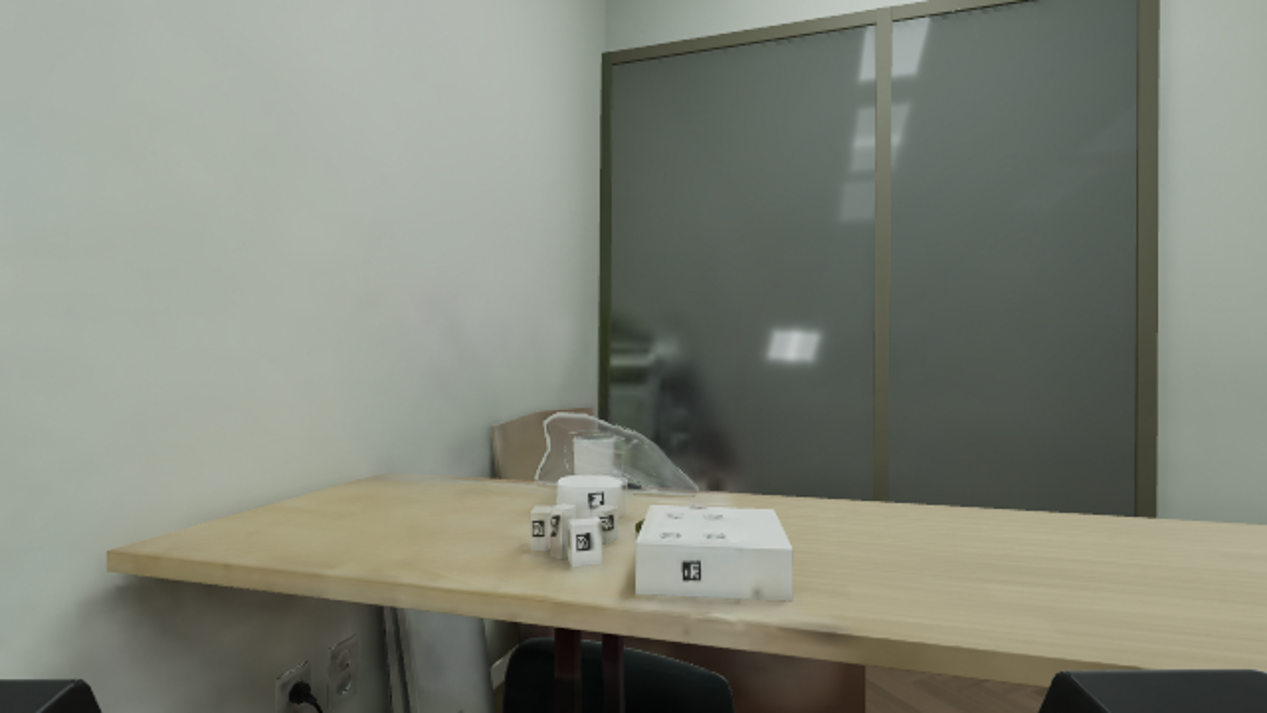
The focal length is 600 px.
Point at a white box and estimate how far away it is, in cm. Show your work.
Location: (717, 535)
Edge pixels: (635, 548), (793, 555)
Span in pixels = √((793 − 635)² + (555 − 548)²) = 158 px
Physical span ≈ 16.3 cm
Distance = focal length × physical span ÷ span in pixels = 600 × 16.3 ÷ 158 = 61.9 cm
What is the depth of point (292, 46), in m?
1.070
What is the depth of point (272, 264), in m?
1.036
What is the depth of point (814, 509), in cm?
99.5
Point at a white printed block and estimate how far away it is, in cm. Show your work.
Location: (561, 521)
Edge pixels: (563, 503), (563, 558)
Span in pixels = 558 − 503 = 55 px
Physical span ≈ 6.7 cm
Distance = focal length × physical span ÷ span in pixels = 600 × 6.7 ÷ 55 = 73.1 cm
